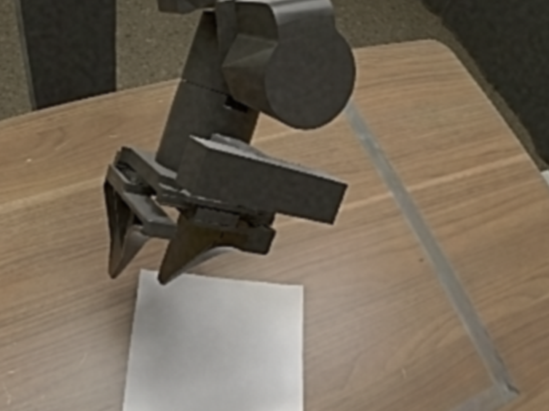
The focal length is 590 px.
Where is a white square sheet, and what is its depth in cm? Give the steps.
Position in the image: (241, 368)
Edge pixels: (129, 353), (303, 370)
Size in pixels = sqrt((303 - 129)^2 + (370 - 353)^2) = 175 px
Real size: about 15.2 cm
Depth = focal length * real size / size in pixels = 590 * 15.2 / 175 = 51.2 cm
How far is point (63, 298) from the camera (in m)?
0.502
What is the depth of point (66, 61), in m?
0.850
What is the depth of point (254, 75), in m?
0.289
